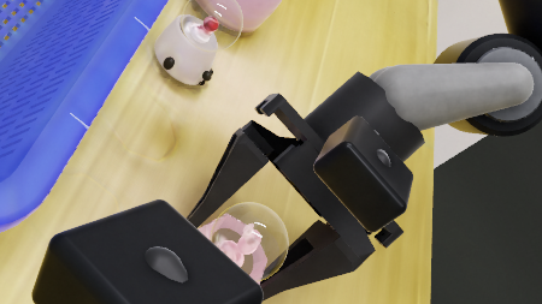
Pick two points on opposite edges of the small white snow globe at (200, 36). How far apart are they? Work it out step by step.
True size ~ 4.1 cm
Edges: (175, 19), (222, 50)
Size in pixels = sqrt((222 - 175)**2 + (50 - 19)**2) = 56 px
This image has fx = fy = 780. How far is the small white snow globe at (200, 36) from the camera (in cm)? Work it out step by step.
Depth = focal length * true size / size in pixels = 780 * 4.1 / 56 = 57.1 cm
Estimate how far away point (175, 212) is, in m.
0.21
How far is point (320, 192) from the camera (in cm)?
42.0
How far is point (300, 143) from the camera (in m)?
0.43
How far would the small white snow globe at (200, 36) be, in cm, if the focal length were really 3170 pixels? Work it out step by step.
Depth = focal length * true size / size in pixels = 3170 * 4.1 / 56 = 232.1 cm
